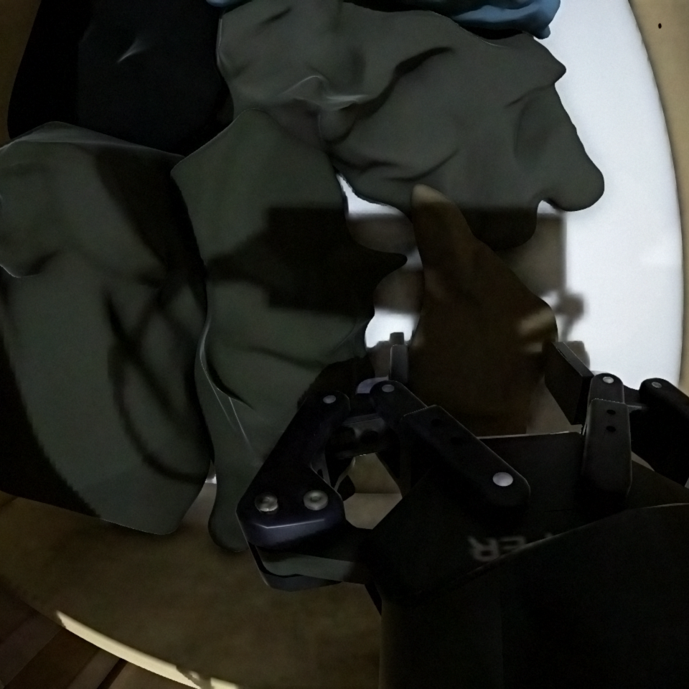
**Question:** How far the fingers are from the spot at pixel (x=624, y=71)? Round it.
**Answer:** 20 cm.

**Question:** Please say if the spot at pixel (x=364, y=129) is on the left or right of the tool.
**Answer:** Left.

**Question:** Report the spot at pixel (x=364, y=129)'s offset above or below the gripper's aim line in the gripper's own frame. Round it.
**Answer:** Up 10 cm.

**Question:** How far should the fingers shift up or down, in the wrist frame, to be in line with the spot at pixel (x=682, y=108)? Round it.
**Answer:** Up 14 cm.

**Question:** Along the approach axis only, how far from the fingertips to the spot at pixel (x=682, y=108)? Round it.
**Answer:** 3 cm.

